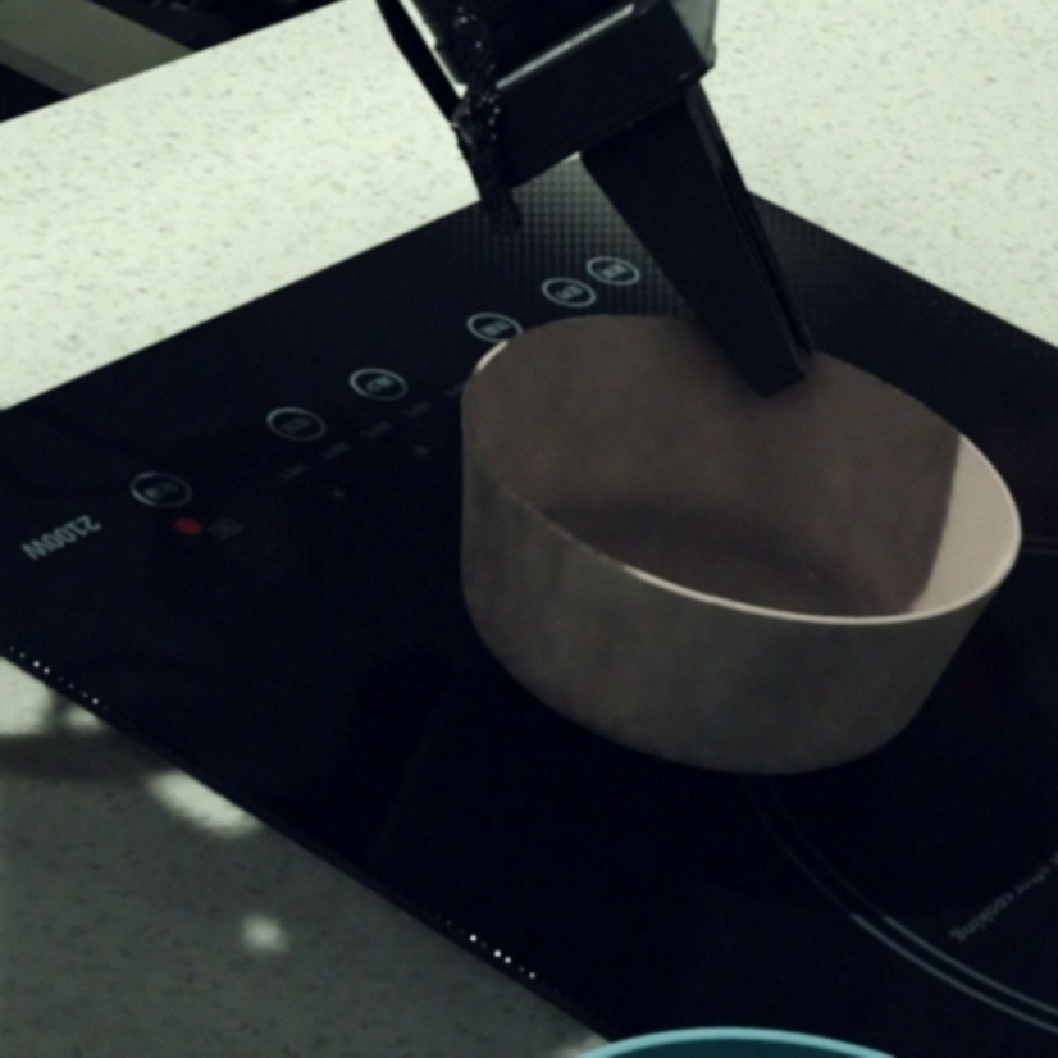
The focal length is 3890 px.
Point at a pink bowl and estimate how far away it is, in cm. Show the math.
Position in the image: (816, 553)
Opposite edges: (463, 483), (978, 616)
Apparent size = sqrt((978 - 463)**2 + (616 - 483)**2) = 532 px
Physical size ~ 10.5 cm
Depth = focal length * physical size / apparent size = 3890 * 10.5 / 532 = 76.8 cm
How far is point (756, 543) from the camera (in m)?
0.85
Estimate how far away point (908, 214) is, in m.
1.05
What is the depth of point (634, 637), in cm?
75.0
